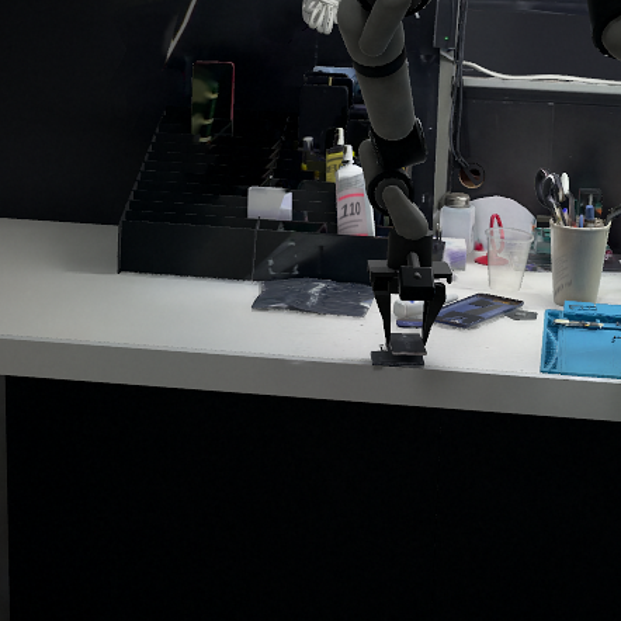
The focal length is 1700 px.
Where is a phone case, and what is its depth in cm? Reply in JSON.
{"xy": [207, 108], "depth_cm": 266.0}
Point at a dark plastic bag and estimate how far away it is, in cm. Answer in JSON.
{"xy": [294, 292], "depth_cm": 239.8}
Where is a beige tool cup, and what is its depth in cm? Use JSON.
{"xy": [575, 246], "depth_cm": 238.0}
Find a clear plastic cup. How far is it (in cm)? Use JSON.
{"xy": [500, 271], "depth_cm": 247.5}
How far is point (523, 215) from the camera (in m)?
2.722
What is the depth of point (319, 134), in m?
2.617
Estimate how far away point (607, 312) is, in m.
2.344
